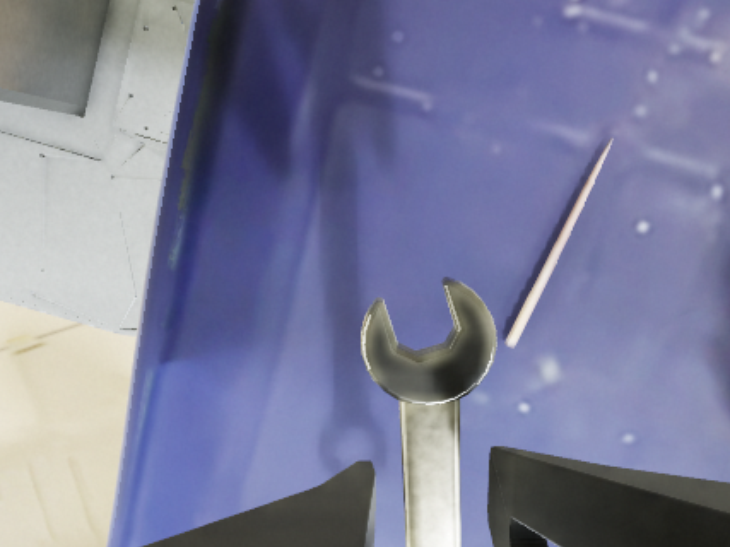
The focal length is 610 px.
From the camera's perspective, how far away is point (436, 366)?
0.330 ft

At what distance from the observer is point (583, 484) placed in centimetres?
6.8

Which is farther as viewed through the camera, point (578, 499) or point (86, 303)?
point (86, 303)

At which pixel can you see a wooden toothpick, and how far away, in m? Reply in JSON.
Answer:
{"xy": [541, 281], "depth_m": 0.153}

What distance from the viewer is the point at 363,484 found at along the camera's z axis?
0.254ft

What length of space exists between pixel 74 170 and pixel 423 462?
0.54m

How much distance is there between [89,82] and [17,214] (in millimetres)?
140

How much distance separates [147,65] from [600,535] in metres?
0.56

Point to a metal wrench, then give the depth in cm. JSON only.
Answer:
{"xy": [424, 383], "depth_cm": 10.1}

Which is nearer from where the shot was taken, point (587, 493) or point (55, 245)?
point (587, 493)

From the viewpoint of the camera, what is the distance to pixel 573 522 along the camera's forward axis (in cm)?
7.1

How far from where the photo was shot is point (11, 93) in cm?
42.8

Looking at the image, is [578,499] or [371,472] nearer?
[578,499]

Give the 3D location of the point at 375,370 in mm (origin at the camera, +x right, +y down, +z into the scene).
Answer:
(2, 16, 101)

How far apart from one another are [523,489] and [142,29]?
55.3 cm

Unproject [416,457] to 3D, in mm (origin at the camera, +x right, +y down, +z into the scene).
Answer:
(9, 31, 104)

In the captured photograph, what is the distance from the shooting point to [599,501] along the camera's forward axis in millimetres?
65

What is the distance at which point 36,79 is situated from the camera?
452mm

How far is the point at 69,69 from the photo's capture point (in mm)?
495
